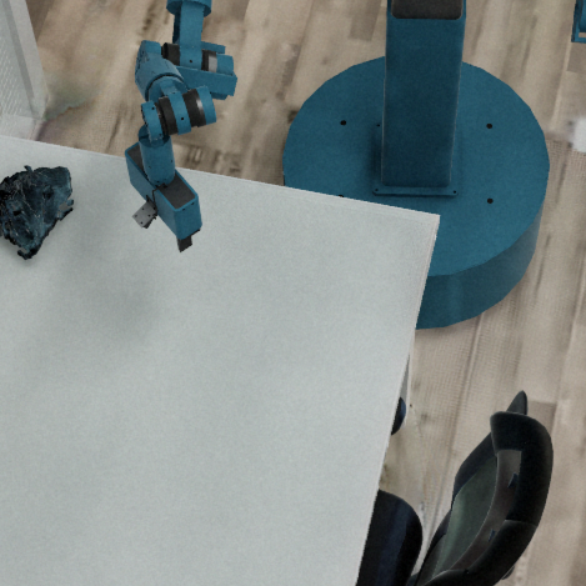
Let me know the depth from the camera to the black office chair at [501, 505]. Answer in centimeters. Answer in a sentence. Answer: It's about 244 centimetres away.
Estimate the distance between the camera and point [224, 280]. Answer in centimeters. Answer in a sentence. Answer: It's 306 centimetres away.
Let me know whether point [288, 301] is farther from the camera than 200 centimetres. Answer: yep
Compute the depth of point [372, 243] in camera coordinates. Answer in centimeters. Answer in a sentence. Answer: I'd say 309 centimetres.
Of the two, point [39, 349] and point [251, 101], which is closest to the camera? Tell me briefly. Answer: Should be point [39, 349].
